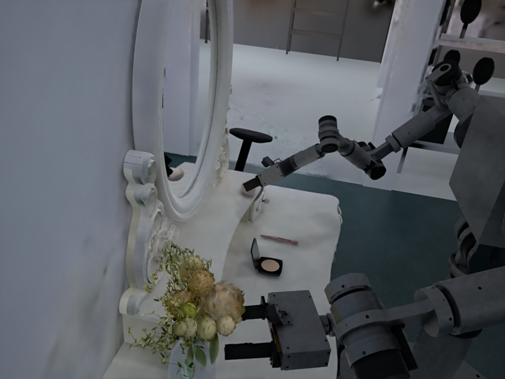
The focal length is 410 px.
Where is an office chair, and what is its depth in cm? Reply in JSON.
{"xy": [254, 136], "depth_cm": 216.3}
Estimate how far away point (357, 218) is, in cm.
290.9
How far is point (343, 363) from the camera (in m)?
1.417
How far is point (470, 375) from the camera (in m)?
1.423
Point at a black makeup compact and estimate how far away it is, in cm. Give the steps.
Pixel: (267, 264)
Opposite edges: (250, 250), (280, 275)
Apparent size = √((280 - 250)² + (275 - 250)²) = 39 px
Actual size ≈ 11.1 cm
Depth = focal length · actual size / apparent size = 410 · 11.1 / 39 = 116.7 cm
